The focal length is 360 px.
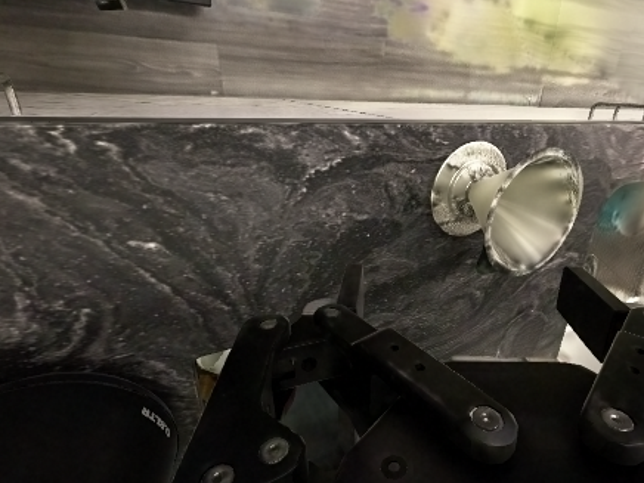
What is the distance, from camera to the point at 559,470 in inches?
2.37

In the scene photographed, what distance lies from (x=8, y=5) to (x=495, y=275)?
3.558 ft

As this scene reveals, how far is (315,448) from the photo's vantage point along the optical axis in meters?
0.641

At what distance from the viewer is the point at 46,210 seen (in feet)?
0.790

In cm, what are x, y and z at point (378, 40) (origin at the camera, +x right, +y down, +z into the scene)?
(18.6, -62.4, 110.7)

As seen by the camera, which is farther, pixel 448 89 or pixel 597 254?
pixel 448 89

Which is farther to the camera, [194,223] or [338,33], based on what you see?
[338,33]

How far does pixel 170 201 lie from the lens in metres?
0.260

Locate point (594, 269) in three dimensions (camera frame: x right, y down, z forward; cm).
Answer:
(63.0, 6.5, 73.6)

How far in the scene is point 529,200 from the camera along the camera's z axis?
1.003ft

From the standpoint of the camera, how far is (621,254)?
2.454ft

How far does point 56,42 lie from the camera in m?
0.900

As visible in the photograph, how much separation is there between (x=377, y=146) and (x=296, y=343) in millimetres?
220

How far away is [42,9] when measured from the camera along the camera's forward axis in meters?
0.874

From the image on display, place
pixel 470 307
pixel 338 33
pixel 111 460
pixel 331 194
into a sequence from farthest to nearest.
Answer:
pixel 338 33 → pixel 470 307 → pixel 331 194 → pixel 111 460

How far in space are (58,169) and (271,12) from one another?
949 millimetres

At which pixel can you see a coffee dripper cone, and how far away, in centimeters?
(538, 206), 30.2 centimeters

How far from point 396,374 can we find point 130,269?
236 mm
